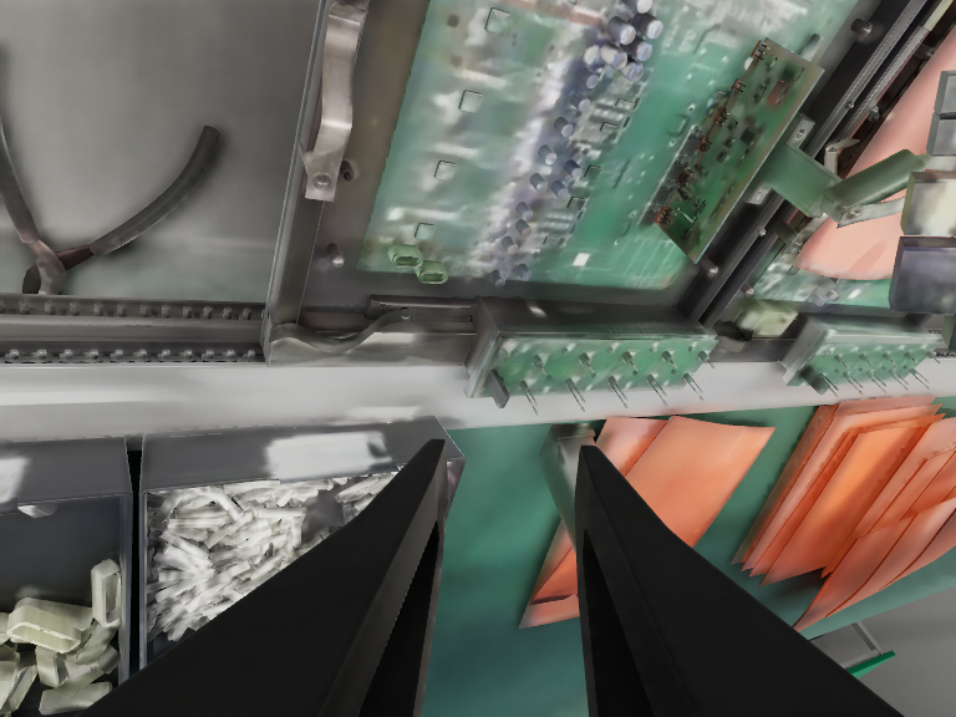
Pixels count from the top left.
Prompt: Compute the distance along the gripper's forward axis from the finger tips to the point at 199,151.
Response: About 9.4 inches.

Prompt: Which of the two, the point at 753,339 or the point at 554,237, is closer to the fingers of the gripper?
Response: The point at 554,237.

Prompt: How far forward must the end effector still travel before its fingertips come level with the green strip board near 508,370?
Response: About 7.9 inches.

